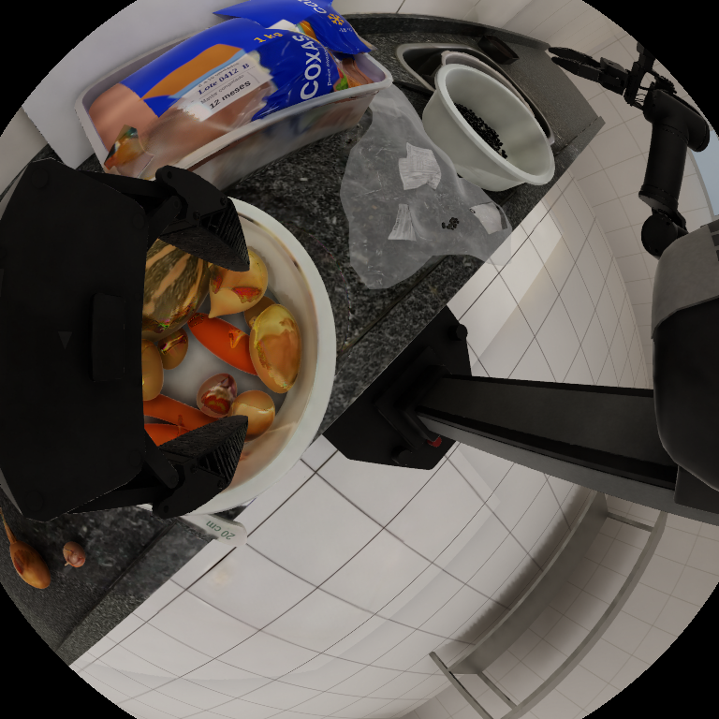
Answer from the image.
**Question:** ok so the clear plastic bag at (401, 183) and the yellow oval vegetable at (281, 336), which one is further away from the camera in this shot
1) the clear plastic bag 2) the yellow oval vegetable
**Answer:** 1)

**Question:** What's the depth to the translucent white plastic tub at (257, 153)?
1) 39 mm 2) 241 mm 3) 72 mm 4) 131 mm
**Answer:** 2)

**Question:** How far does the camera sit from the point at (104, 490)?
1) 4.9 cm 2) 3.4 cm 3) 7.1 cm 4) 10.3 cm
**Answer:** 1)

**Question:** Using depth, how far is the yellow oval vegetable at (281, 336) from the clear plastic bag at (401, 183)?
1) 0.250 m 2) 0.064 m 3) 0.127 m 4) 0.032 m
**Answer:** 1)

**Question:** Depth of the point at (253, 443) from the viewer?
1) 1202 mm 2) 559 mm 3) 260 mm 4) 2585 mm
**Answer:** 3)

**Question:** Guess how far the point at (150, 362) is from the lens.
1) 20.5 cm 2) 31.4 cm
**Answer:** 1)

